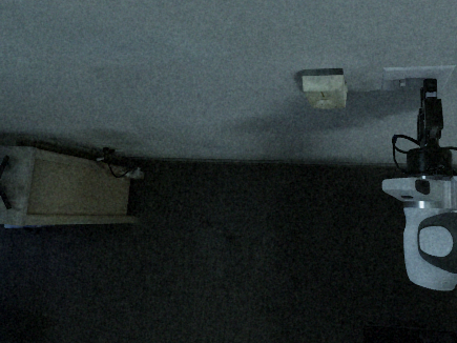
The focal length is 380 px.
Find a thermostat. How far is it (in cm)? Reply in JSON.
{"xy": [320, 88], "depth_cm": 68.5}
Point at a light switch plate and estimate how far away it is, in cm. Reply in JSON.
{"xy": [416, 80], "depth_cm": 70.4}
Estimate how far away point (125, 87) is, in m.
0.873
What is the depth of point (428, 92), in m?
0.682
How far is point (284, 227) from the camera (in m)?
1.948
